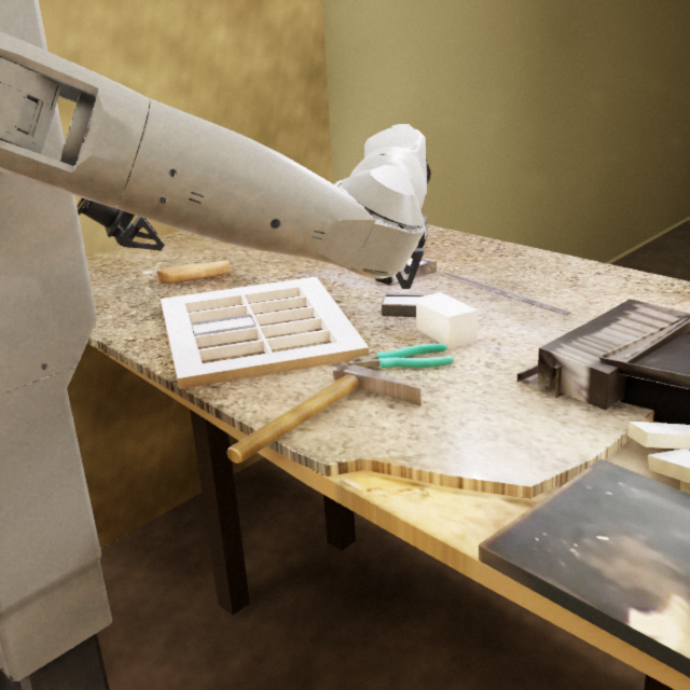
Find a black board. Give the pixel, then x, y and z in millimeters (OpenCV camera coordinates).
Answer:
[639, 591], at (277, 231, 781)

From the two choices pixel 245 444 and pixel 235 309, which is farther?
pixel 235 309

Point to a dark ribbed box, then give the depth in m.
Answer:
(616, 326), 1.197 m

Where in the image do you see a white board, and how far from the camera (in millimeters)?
[658, 463], 978 millimeters

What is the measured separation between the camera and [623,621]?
0.746 meters

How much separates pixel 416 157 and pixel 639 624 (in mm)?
706

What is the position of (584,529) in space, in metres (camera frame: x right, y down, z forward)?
(0.251, 0.194, 0.871)

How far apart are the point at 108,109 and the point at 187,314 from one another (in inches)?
28.40

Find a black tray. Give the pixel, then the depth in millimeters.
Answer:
[651,384], 1090 millimeters

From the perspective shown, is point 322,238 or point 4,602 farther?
point 4,602

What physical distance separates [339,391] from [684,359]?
46.7 centimetres

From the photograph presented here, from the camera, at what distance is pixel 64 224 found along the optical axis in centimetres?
100.2

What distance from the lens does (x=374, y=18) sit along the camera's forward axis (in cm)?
284.9

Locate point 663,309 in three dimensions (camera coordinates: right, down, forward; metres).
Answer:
(0.472, -0.052, 1.232)

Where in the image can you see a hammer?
(251, 446)

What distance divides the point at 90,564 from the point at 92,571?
0.021 meters

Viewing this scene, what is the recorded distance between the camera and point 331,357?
1283 millimetres

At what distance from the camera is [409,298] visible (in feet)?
4.865

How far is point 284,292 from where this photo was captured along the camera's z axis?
1.564 meters

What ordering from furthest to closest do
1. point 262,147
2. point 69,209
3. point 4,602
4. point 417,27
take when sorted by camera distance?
point 417,27 → point 4,602 → point 69,209 → point 262,147

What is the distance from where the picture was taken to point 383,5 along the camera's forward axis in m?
2.865

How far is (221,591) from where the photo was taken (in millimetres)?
2194
